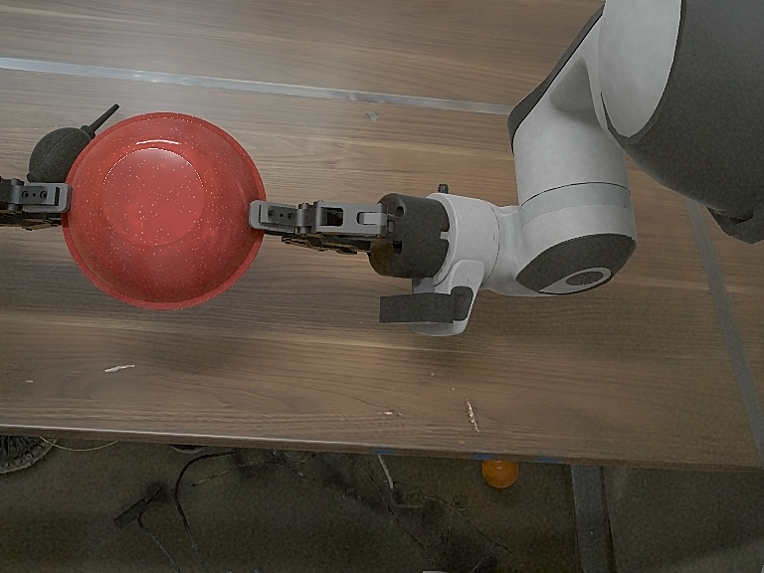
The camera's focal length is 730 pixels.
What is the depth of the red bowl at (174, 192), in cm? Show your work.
True size ~ 16.0 cm
Edges: (157, 310), (169, 112)
Size in pixels = sqrt((169 - 157)**2 + (310 - 112)**2) = 198 px
Distance from the camera = focal length * true size / size in pixels = 730 * 16.0 / 198 = 59.0 cm
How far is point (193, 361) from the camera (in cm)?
73.1
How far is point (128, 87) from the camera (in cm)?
90.6
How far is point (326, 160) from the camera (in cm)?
89.0
